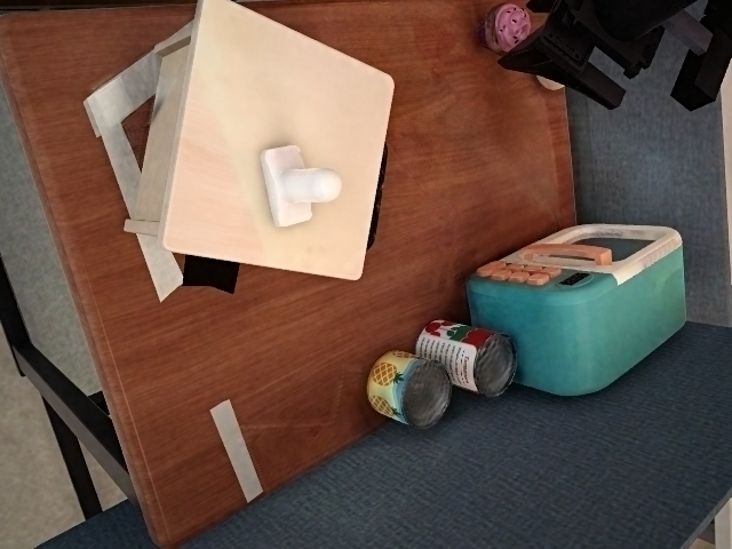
Work out which of the surface at (191, 498) and the surface at (1, 22) is closer to the camera.
the surface at (1, 22)
depth of the light wooden cabinet at (240, 89)
about 35.9cm
Hey, which is nearer the camera, the surface at (726, 525) or the surface at (382, 366)?
the surface at (382, 366)
What depth would a depth sensor at the camera report for the surface at (564, 349)?
about 55.4cm
Give me the depth of the surface at (21, 82).
about 37.6cm
How far back from the lens is the surface at (474, 281)?
about 62.3cm
What's the as-the-crow-flies distance from the surface at (564, 349) to the surface at (474, 281)?
about 11.6cm
